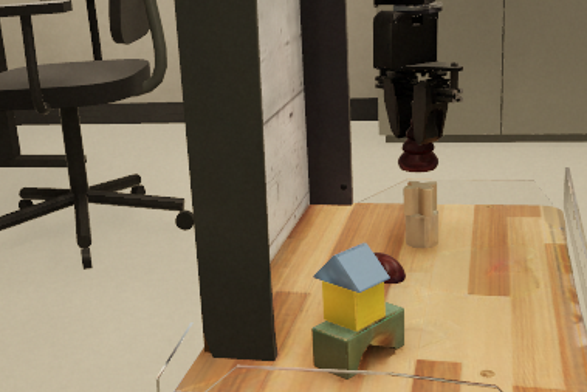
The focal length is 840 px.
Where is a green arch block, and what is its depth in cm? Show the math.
Location: (327, 349)
Opposite edges: (313, 353), (404, 326)
Span in pixels = sqrt((404 - 313)^2 + (353 - 326)^2) = 95 px
Real span: about 6.6 cm
Depth = focal length * real span / span in pixels = 840 * 6.6 / 95 = 58.4 cm
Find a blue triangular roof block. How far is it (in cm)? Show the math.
Location: (353, 262)
Opposite edges: (328, 283), (377, 258)
Span in pixels = sqrt((377 - 328)^2 + (283 - 258)^2) = 55 px
Real span: about 3.6 cm
Depth = focal length * real span / span in pixels = 840 * 3.6 / 55 = 55.0 cm
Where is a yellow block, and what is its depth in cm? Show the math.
Location: (341, 302)
Opposite edges: (323, 305), (385, 307)
Span in pixels = sqrt((385 - 323)^2 + (307 - 305)^2) = 62 px
Real span: about 4.0 cm
Depth = focal length * real span / span in pixels = 840 * 4.0 / 62 = 54.2 cm
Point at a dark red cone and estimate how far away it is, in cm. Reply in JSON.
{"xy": [420, 163], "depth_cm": 71.0}
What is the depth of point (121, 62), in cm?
252.5
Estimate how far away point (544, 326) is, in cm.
58.4
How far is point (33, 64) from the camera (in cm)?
208.7
